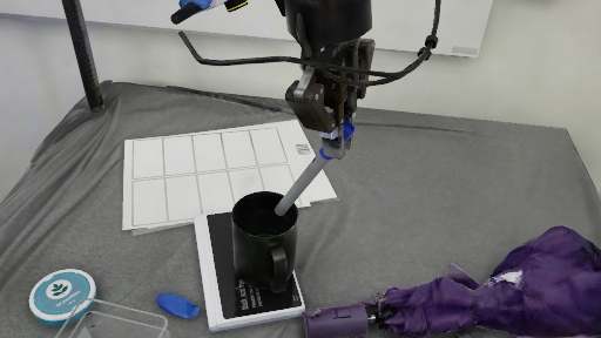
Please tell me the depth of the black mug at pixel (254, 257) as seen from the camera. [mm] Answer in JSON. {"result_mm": 674}
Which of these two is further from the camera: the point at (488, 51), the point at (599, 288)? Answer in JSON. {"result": "point at (488, 51)"}
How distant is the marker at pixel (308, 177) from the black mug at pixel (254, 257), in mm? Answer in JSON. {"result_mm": 139}
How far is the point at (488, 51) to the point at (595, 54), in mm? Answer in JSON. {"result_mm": 180}
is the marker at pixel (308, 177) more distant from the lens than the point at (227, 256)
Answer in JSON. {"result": false}
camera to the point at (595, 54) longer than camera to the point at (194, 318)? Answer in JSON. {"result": true}
